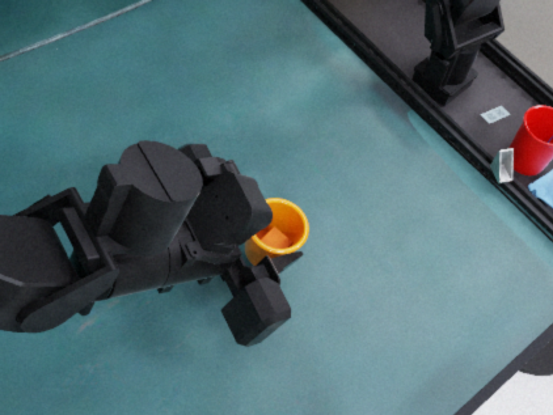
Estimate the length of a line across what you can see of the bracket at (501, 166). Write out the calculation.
Real size ≈ 3.9 cm
Edges: (501, 150), (501, 182)
Size in pixels = 182 - 150 = 32 px
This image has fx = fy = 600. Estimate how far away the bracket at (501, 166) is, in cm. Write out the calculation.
Distance = focal length * real size / size in pixels = 600 * 3.9 / 32 = 73.1 cm
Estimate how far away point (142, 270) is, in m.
0.458
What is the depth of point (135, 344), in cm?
58.9
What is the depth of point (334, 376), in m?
0.603
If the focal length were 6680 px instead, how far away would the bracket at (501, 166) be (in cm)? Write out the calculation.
Distance = focal length * real size / size in pixels = 6680 * 3.9 / 32 = 814.1 cm
